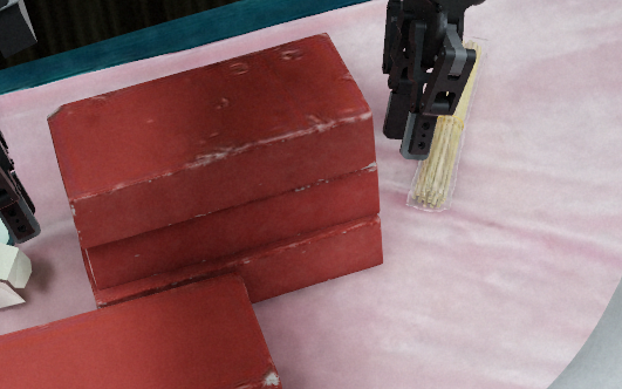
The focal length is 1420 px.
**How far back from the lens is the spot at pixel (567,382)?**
about 0.624 meters

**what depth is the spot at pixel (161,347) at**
about 1.080 meters

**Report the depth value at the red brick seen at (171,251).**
about 1.119 meters

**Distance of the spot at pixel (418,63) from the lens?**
about 1.060 meters

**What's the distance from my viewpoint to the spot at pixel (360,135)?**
about 1.098 meters

